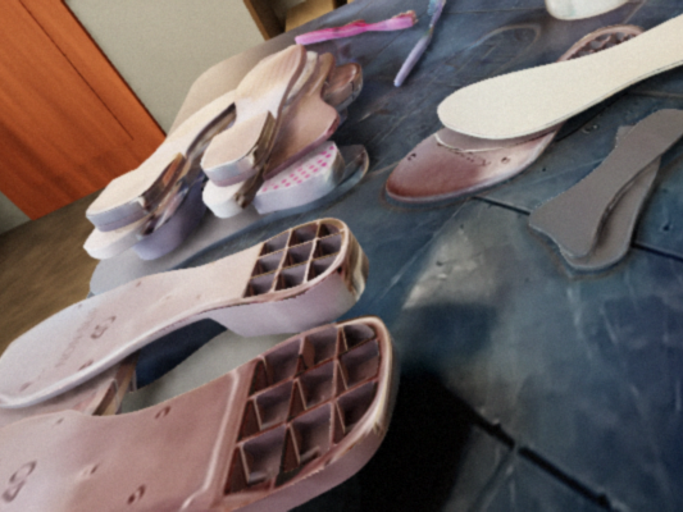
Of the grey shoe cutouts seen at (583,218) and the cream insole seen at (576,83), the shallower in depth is the grey shoe cutouts.
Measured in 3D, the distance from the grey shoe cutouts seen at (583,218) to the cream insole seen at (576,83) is 13.6 cm.
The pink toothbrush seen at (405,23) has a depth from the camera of 62.6 cm.
